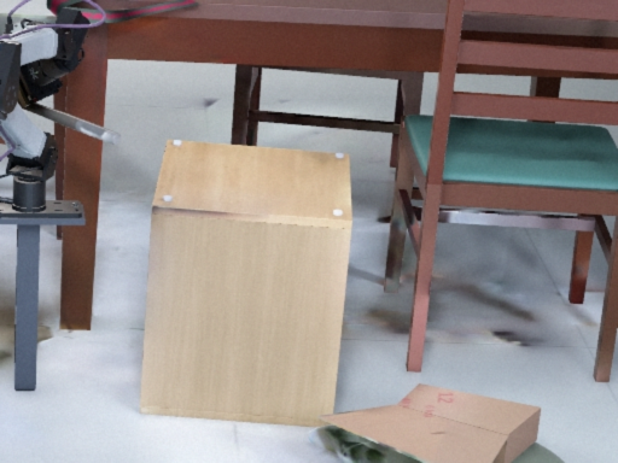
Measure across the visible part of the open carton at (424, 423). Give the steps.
Real size ≈ 34.3 cm
Edges: (354, 410), (532, 444)
Apparent size = √((532 - 354)² + (444 - 410)²) = 181 px
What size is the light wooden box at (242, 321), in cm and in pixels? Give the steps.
Real size ≈ 56.2 cm
Edges: (235, 420), (257, 147)
Apparent size = √((257 - 235)² + (420 - 147)²) = 274 px
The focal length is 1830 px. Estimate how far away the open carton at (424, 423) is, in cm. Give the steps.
Depth = focal length · real size / apparent size = 1830 · 34.3 / 181 = 346.8 cm
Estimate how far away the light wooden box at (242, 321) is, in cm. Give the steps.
Depth = focal length · real size / apparent size = 1830 · 56.2 / 274 = 375.4 cm
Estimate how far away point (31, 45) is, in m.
3.329
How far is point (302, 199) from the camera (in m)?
3.514
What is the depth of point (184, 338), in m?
3.517
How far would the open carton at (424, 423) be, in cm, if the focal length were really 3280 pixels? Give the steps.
Depth = focal length · real size / apparent size = 3280 · 34.3 / 181 = 621.6 cm
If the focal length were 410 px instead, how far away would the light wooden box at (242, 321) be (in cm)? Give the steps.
Depth = focal length · real size / apparent size = 410 · 56.2 / 274 = 84.1 cm
